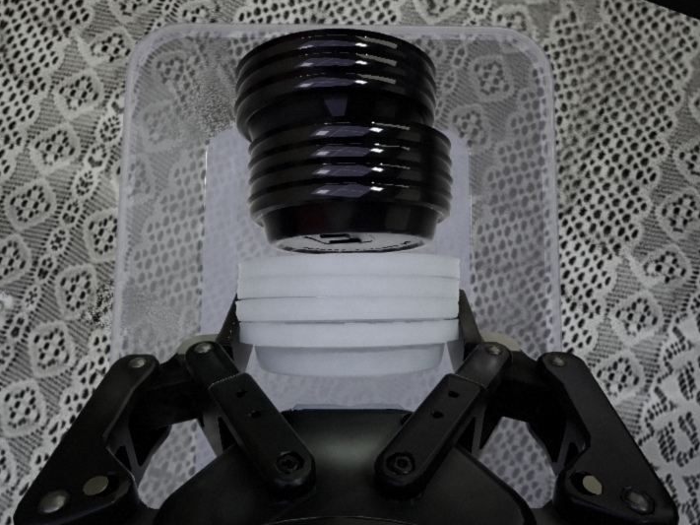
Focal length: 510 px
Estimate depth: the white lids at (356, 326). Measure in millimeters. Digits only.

151

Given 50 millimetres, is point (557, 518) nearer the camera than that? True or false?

False.

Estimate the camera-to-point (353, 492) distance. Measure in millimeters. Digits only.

113

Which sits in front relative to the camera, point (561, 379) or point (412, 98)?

point (561, 379)

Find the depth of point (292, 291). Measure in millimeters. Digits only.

155

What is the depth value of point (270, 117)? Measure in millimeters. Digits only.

186

